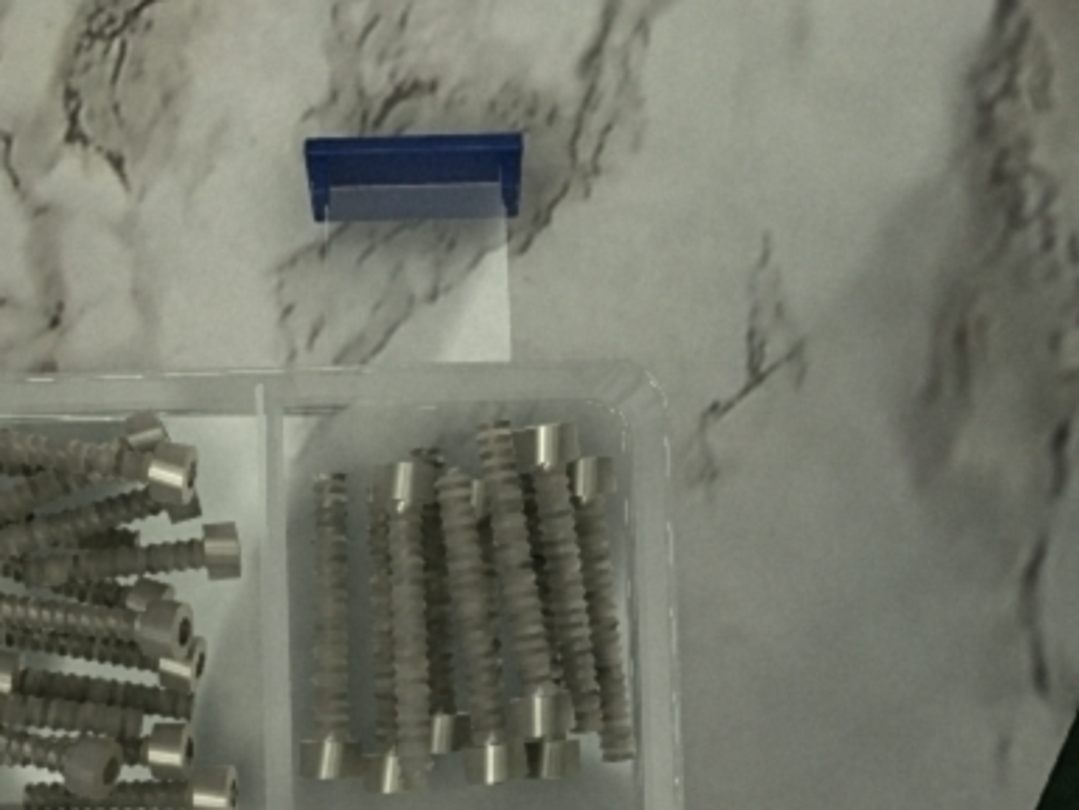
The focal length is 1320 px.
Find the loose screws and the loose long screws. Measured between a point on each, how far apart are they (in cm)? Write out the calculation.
Loose screws: at (40, 699), depth ≈ 16.8 cm
Loose long screws: at (533, 570), depth ≈ 17.3 cm
Difference in the image plane ≈ 6.5 cm
Depth difference = 17.3 - 16.8 = 0.5 cm
Straight-line distance = √(difference in the image plane² + depth difference²) = √(6.5² + 0.5²) = 6.5 cm
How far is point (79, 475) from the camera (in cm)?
16.9
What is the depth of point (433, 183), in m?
0.167
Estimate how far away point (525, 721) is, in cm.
16.4
